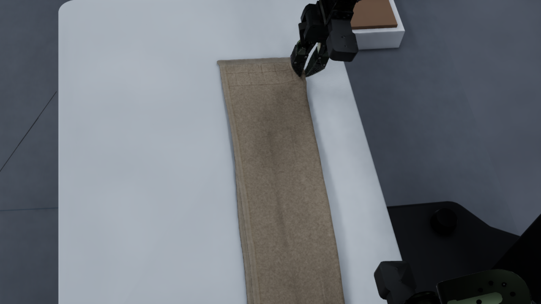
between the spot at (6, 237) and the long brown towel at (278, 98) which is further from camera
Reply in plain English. Of the spot at (6, 237) and the long brown towel at (278, 98), the one farther from the camera is the spot at (6, 237).
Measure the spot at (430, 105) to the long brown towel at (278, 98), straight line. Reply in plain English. distance from the spot at (430, 105) to the long brown towel at (278, 98) is roughly 4.0 feet
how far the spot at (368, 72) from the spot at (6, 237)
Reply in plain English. The real-world distance between the spot at (368, 72) and the spot at (6, 237) is approximately 4.5 feet.
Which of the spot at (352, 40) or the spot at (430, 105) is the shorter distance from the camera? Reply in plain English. Comparing how far the spot at (352, 40) and the spot at (430, 105) are from the camera, the nearer is the spot at (352, 40).
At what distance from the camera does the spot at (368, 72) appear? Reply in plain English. Judging by eye, the spot at (368, 72) is 8.5 feet from the camera.
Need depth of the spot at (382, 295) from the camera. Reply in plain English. In this image, the depth of the spot at (382, 295) is roughly 3.2 feet.
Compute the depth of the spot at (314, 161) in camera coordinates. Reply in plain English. Seen from the camera, the spot at (314, 161) lies at a depth of 4.4 feet.
